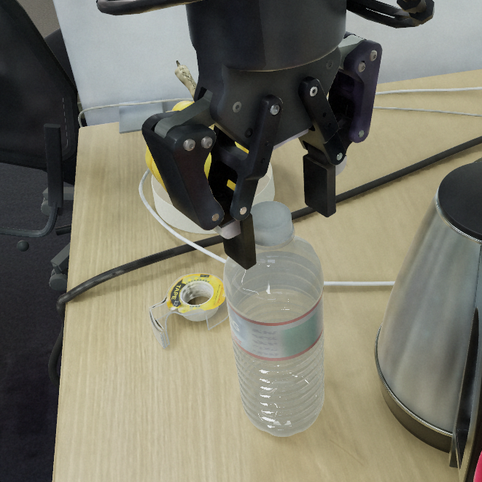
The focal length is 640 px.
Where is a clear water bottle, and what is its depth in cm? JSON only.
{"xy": [294, 332], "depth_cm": 40.3}
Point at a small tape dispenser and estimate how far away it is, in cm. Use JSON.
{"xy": [208, 283], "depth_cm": 58.0}
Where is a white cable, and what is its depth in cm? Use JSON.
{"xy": [141, 194], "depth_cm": 67.0}
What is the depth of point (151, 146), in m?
0.301
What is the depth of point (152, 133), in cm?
29.3
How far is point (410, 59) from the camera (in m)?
0.912
